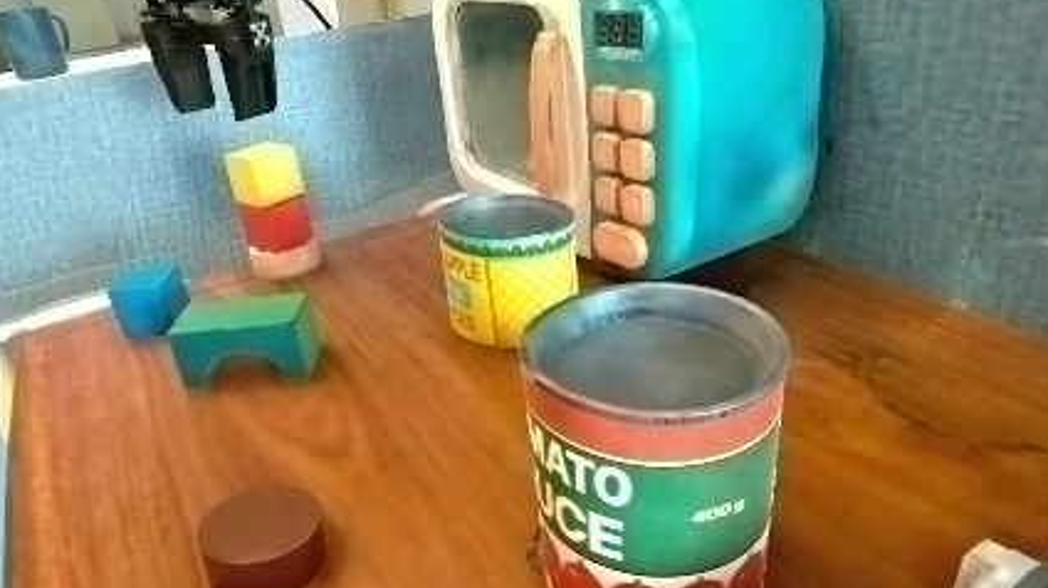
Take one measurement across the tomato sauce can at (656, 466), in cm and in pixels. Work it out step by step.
Real size: about 6.1 cm
Edge pixels: (534, 466), (776, 466)
Apparent size = 776 - 534 = 242 px
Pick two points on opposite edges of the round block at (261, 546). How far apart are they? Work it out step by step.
Real size: about 3.9 cm
Edge pixels: (203, 561), (326, 530)
Apparent size = sqrt((326 - 203)^2 + (561 - 530)^2) = 127 px
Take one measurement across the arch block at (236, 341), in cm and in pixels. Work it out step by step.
Real size: about 6.7 cm
Edge pixels: (170, 348), (318, 334)
Apparent size = sqrt((318 - 170)^2 + (348 - 334)^2) = 149 px
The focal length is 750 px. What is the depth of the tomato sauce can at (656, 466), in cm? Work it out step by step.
Distance = focal length * real size / apparent size = 750 * 6.1 / 242 = 18.9 cm
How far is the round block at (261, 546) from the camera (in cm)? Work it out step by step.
Distance = focal length * real size / apparent size = 750 * 3.9 / 127 = 23.0 cm
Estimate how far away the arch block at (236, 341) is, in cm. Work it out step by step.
Distance = focal length * real size / apparent size = 750 * 6.7 / 149 = 33.7 cm
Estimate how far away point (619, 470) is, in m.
0.178
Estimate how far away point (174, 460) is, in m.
0.310
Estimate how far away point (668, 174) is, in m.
0.337
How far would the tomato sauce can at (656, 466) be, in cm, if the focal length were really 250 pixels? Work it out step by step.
Distance = focal length * real size / apparent size = 250 * 6.1 / 242 = 6.3 cm
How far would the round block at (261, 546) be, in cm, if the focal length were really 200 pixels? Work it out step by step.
Distance = focal length * real size / apparent size = 200 * 3.9 / 127 = 6.1 cm
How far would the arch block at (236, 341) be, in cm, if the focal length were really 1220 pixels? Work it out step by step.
Distance = focal length * real size / apparent size = 1220 * 6.7 / 149 = 54.9 cm
